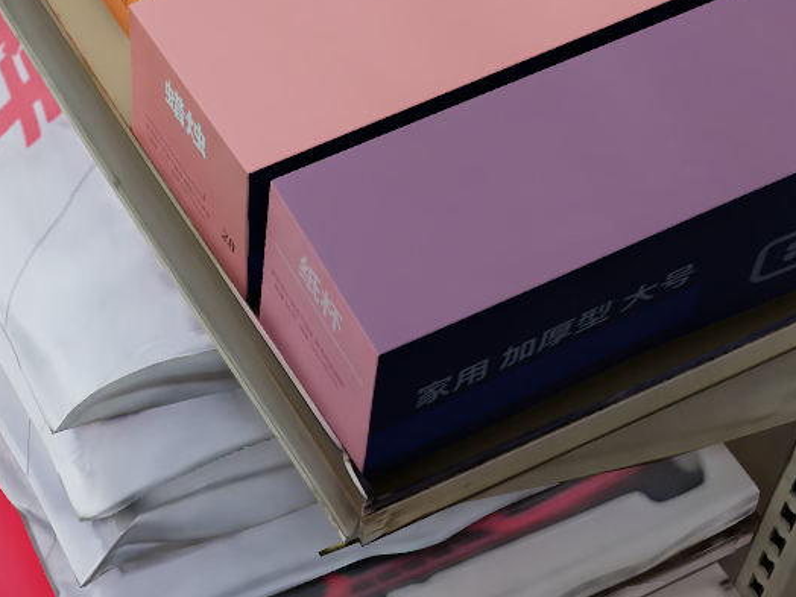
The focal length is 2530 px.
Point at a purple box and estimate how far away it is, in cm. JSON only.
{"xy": [573, 231], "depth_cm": 103.7}
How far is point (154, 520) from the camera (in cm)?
124.0
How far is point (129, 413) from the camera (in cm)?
123.2
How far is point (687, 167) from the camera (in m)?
1.057
